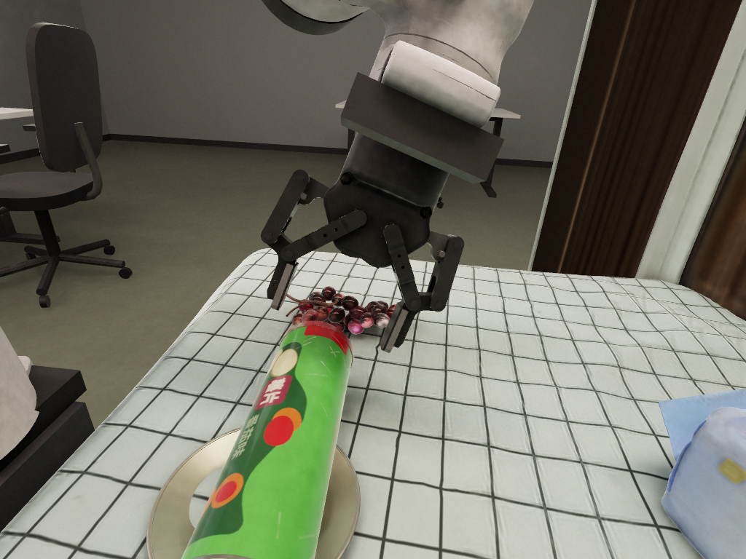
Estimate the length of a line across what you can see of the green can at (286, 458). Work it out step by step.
Real size ≈ 6.4 cm
Opposite edges: (238, 436), (329, 478)
Size in the image = √((329 - 238)² + (478 - 436)²) = 100 px
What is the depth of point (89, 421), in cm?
38.4
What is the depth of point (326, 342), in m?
0.344
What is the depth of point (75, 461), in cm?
31.5
